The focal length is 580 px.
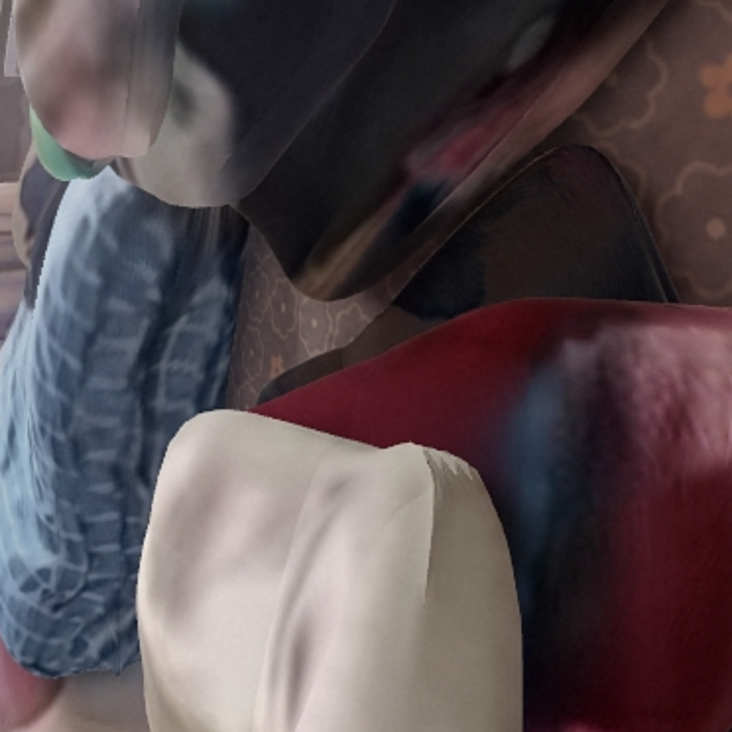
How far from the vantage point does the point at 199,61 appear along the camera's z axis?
16.9 cm

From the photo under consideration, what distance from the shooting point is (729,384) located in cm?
9.4

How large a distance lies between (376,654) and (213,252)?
38.0cm

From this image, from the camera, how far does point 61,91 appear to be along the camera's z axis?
155mm

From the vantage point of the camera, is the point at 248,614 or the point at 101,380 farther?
the point at 101,380

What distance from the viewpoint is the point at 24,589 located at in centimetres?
47.2

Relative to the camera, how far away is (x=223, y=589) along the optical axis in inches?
7.32

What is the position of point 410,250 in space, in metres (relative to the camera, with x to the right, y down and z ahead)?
(0.021, -0.054, 0.266)

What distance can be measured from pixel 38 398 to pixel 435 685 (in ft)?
1.494

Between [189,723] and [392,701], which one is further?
[189,723]

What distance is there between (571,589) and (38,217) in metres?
1.092

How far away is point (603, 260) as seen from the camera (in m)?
0.171

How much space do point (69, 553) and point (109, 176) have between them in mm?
340

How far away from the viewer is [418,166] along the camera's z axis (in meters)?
0.210

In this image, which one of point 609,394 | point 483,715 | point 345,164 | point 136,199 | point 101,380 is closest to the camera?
point 483,715

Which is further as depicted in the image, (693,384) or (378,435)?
(378,435)

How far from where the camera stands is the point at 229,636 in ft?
0.582

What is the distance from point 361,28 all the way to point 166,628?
0.746 ft

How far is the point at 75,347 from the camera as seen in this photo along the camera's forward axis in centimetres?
41.6

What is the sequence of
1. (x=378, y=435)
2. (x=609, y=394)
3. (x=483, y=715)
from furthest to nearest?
(x=378, y=435) > (x=609, y=394) > (x=483, y=715)

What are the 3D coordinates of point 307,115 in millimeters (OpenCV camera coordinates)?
(-21, -96, 206)

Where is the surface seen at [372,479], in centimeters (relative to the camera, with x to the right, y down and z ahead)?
(0.2, 2.4, 11.9)

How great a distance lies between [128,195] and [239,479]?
0.285 m
